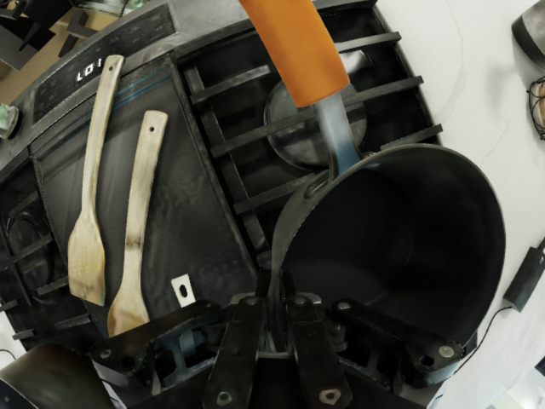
Could you estimate how far the wooden spoon seen at <129, 307> is from the camera? [centimetres] Use a full sentence.
Answer: The image puts the wooden spoon seen at <129, 307> at a depth of 26.0 cm.
What distance separates the small black box seen at <532, 263> from the camera? [centimetres] Use a full sentence.
Answer: From where the picture was taken, the small black box seen at <532, 263> is about 28.6 cm away.
How much distance separates the camera from the black stove grate seen at <233, 181>? [centimetres] Use a full sentence.
Answer: The black stove grate seen at <233, 181> has a depth from the camera of 27.2 cm.
How far away does the point at <105, 308> sit from the point where this was shot? [centimetres] Use a full sentence.
Answer: The point at <105, 308> appears at a camera distance of 26.7 cm.
